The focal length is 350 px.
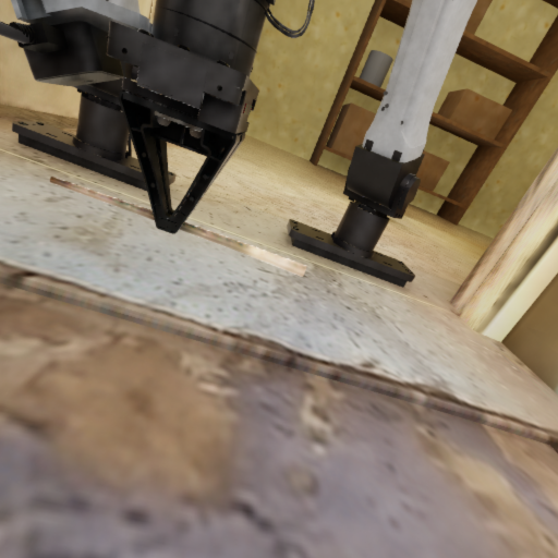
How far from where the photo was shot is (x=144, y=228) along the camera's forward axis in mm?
356

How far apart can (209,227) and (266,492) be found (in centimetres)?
33.9

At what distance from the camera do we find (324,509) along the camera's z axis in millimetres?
157

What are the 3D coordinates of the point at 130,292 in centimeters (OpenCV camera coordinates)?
(-10.6, 1.1, 24.2)

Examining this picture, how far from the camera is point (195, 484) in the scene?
0.142 meters

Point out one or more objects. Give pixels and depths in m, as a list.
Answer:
- thin wooden stick (197,231): 0.246 m

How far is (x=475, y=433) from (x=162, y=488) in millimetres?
240

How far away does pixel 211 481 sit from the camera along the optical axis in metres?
0.147

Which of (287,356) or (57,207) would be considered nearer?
(287,356)

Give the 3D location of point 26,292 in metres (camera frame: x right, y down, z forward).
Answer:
(-0.159, 0.010, 0.210)

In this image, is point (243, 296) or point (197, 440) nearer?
point (197, 440)

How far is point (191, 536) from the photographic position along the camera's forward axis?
12.3 centimetres

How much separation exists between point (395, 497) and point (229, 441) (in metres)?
0.093

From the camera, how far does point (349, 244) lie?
1.673 feet

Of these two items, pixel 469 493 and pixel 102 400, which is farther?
pixel 469 493

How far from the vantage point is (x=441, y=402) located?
0.277 meters

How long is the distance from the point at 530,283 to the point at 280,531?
449 millimetres

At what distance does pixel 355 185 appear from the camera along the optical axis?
1.604 feet
